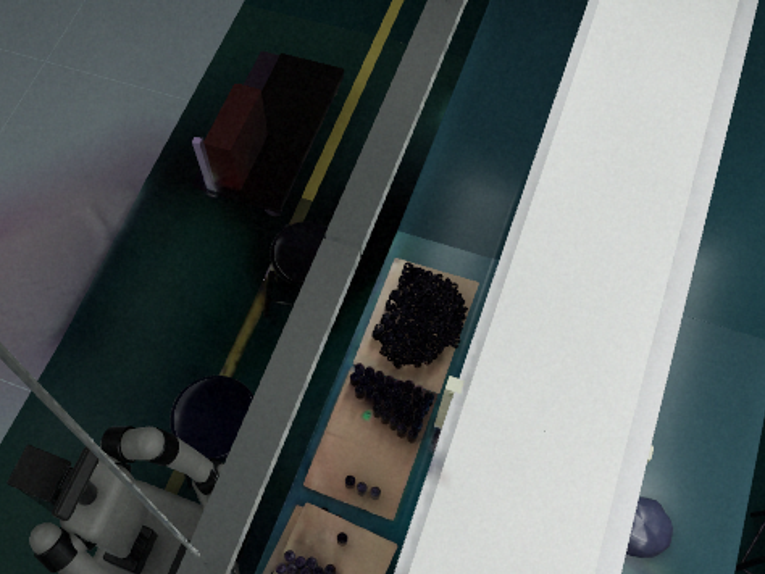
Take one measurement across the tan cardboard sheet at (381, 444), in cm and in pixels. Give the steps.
Physical size ~ 28.1 cm
Edges: (327, 426), (416, 457)
Apparent size = sqrt((416 - 327)**2 + (457 - 426)**2) = 94 px
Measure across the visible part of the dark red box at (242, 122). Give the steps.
Physical size ~ 41.7 cm
Edges: (214, 180), (259, 90)
Apparent size = sqrt((259 - 214)**2 + (180 - 90)**2) = 101 px
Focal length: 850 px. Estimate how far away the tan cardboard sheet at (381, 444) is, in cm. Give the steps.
Depth = focal length * physical size / apparent size = 850 * 28.1 / 94 = 254.1 cm
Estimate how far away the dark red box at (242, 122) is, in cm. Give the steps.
Depth = focal length * physical size / apparent size = 850 * 41.7 / 101 = 350.9 cm
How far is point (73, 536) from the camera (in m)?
2.11
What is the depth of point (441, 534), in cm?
210.3
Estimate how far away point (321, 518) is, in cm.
243.7
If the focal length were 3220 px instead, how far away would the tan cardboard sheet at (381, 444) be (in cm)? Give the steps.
Depth = focal length * physical size / apparent size = 3220 * 28.1 / 94 = 962.6 cm
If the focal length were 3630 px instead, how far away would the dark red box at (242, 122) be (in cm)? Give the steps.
Depth = focal length * physical size / apparent size = 3630 * 41.7 / 101 = 1498.7 cm
